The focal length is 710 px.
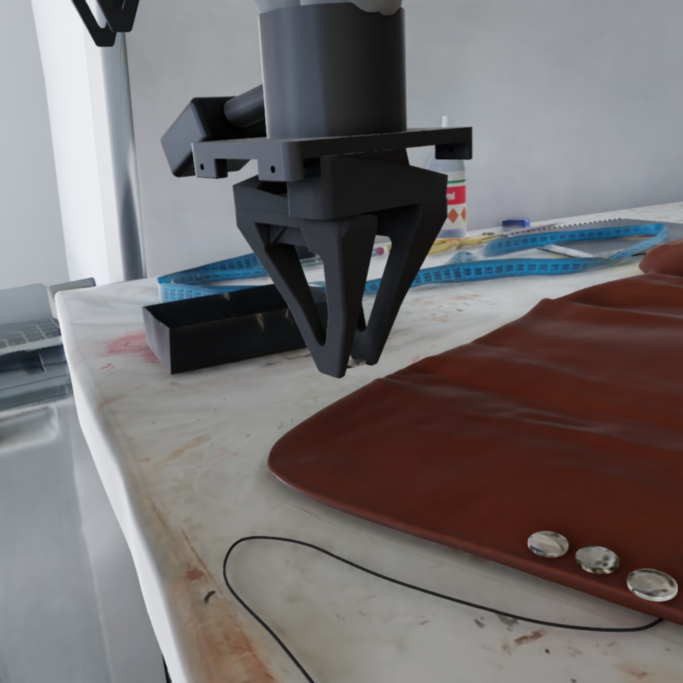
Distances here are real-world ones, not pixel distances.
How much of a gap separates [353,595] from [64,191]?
5.808ft

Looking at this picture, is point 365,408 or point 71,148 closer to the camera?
point 365,408

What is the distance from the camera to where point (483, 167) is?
36.71 inches

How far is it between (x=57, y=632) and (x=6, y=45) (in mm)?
1663

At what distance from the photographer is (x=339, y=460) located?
12.22 inches

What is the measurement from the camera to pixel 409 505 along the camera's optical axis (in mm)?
267

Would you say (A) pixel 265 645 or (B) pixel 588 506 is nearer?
(A) pixel 265 645

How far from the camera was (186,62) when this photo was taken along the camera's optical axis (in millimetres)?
748

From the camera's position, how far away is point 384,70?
0.863 ft

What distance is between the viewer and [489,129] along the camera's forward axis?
922 millimetres

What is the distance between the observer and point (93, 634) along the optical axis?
768 millimetres

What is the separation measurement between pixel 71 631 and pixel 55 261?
4.918ft

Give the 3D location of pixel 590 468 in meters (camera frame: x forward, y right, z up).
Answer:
(0.286, 0.100, -0.051)

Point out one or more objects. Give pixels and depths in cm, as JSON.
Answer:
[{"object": "black thread", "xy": [459, 601], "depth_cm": 22.3}, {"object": "blue tape measure", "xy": [491, 270], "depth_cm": 65.7}, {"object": "shiny round disc", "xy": [666, 585], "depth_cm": 21.1}]

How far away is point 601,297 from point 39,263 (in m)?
1.84

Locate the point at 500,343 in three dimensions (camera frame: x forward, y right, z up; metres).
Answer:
(0.450, 0.100, -0.001)

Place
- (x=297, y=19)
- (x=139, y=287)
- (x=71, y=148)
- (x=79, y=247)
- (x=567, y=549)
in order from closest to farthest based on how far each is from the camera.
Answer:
1. (x=567, y=549)
2. (x=297, y=19)
3. (x=139, y=287)
4. (x=71, y=148)
5. (x=79, y=247)

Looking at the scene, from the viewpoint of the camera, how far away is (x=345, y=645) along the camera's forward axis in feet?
0.69
